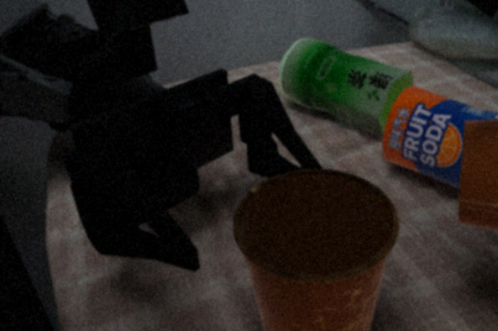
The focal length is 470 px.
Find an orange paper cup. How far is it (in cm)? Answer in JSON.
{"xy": [310, 246], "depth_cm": 26.6}
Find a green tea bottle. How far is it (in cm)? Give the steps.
Position in the image: (309, 73)
Opposite edges: (331, 113), (354, 55)
Span in the image = √((354 − 331)² + (113 − 55)²) = 62 px
Physical span ≈ 5.9 cm
Distance = focal length × physical span / span in the image = 470 × 5.9 / 62 = 44.7 cm
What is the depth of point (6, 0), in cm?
35.1
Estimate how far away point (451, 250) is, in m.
0.316
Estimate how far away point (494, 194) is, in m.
0.212
